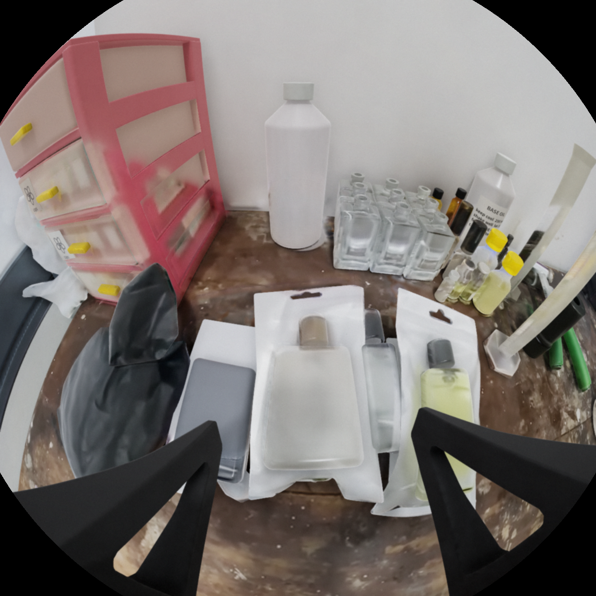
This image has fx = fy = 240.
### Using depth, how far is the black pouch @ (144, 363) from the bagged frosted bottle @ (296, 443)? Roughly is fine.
10 centimeters

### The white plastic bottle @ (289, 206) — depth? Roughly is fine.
21 centimeters

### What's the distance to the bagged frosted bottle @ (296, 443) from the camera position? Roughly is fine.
10 centimeters

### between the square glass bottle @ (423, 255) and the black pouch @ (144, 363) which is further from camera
The square glass bottle

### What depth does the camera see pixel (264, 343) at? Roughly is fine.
15 centimeters

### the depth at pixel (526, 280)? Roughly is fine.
22 centimeters

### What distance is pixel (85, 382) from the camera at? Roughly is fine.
10 centimeters

